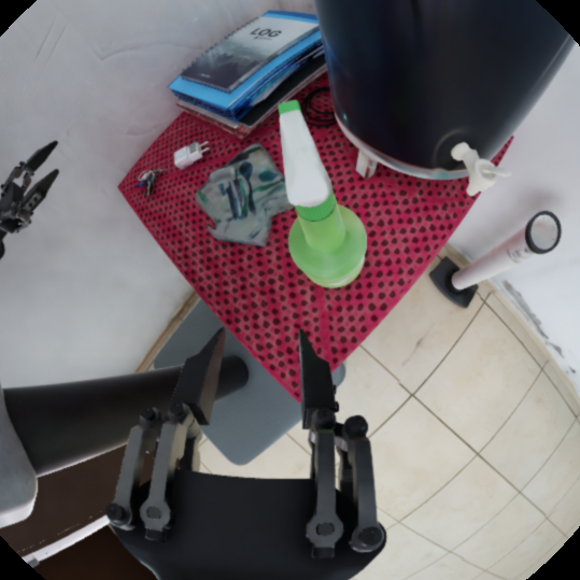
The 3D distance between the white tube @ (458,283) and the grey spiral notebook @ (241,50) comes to 97 cm.
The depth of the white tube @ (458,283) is 84 cm.
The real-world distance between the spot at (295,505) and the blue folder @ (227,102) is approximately 46 cm.
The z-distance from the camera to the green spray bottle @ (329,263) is 25 cm.
